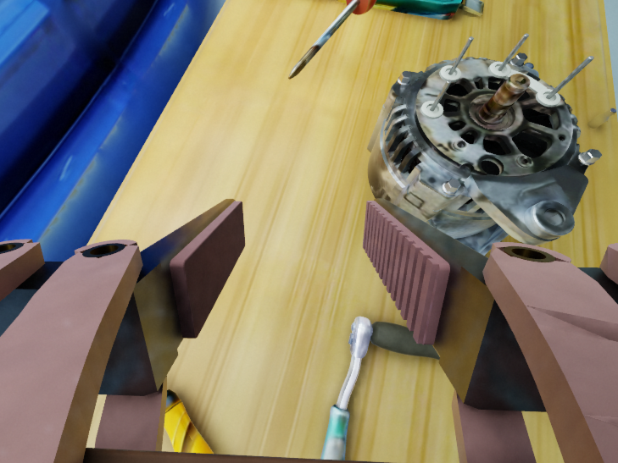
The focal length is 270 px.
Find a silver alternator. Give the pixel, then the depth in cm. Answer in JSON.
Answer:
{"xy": [463, 131], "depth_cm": 20.8}

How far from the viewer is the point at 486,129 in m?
0.21

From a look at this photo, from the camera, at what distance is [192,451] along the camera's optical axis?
21.5cm

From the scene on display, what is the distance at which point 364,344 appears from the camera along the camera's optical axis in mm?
256

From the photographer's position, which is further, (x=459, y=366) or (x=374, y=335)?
(x=374, y=335)

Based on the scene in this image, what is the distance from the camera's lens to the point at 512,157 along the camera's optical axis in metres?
0.20

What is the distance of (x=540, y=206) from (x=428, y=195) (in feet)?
0.20

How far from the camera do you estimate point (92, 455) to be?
18mm

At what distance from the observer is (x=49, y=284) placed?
0.100 ft

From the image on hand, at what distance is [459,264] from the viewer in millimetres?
52

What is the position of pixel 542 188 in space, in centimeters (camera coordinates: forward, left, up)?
(19.1, -15.0, 2.8)

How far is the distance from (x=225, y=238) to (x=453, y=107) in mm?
235

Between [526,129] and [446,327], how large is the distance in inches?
8.83

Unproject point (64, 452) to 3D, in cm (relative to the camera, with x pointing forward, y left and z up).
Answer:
(1.5, 1.5, -1.4)

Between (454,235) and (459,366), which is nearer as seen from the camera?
(459,366)

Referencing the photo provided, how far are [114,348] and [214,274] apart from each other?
0.03 meters

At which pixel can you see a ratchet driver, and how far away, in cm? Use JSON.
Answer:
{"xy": [334, 440], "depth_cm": 23.0}

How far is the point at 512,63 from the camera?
24.3 centimetres

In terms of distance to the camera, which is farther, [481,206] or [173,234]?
[481,206]
